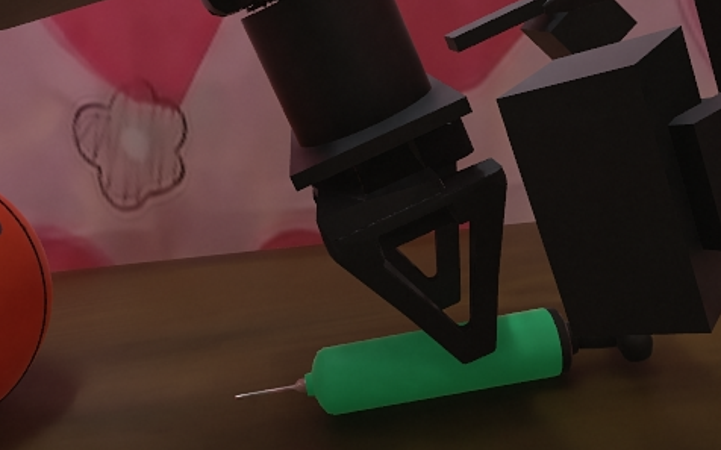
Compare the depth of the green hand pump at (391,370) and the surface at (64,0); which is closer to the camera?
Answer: surface at (64,0)
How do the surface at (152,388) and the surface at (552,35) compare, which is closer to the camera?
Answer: surface at (552,35)
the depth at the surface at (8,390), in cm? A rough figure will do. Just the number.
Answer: 38
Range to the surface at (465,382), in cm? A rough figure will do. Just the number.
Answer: 34
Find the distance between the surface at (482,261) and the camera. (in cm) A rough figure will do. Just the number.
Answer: 30
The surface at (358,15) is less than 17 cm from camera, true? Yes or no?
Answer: no
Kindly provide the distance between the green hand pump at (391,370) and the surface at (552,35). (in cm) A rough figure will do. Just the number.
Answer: 15
